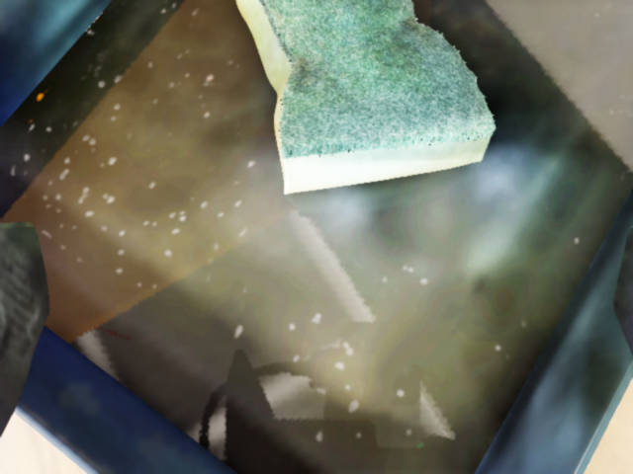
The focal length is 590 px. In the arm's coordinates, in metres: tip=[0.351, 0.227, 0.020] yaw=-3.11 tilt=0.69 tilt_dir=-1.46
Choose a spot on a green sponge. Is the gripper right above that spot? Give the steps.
Green sponge: pixel (382, 119)
Going straight down, the gripper lands at: (344, 338)
Gap right in the image ≈ 0.011 m
Gap up in the image ≈ 0.050 m
Image right, in the arm's axes = (cos(yaw), sin(yaw)) = (cos(-3.11), sin(-3.11)) = (-1.000, -0.032)
Image up, in the arm's axes = (-sin(yaw), cos(yaw)) = (0.032, -1.000)
Move = gap right × image right + gap up × image up = 0.011 × (-1.000, -0.032) + 0.050 × (0.032, -1.000) = (-0.009, -0.050) m
New position = tip + move = (0.351, 0.227) + (-0.009, -0.050) = (0.342, 0.177) m
Distance to move = √((-0.009)² + (-0.050)²) = 0.051 m
Lined up (within 0.02 m)? 0.051 ≥ 0.02, so no
